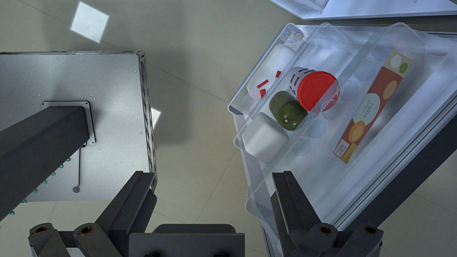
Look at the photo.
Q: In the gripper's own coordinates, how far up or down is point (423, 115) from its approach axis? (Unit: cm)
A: 3.6 centimeters down
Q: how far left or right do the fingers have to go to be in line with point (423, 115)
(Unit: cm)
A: 31.3 centimeters to the right
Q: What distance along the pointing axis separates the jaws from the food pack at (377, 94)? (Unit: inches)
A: approximately 13.0 inches
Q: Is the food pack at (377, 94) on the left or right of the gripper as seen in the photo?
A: right
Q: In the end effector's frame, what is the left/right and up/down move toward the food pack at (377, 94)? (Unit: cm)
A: 27.1 centimeters to the right; 1.9 centimeters down
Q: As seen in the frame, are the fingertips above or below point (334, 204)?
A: above
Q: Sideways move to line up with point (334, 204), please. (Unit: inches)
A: 7.6 inches to the right
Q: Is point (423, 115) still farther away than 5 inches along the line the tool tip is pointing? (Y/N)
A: Y
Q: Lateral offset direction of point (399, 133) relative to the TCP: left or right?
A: right
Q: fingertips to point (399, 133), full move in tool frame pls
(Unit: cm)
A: 28.5 centimeters to the right; 6.8 centimeters down; 26.7 centimeters forward
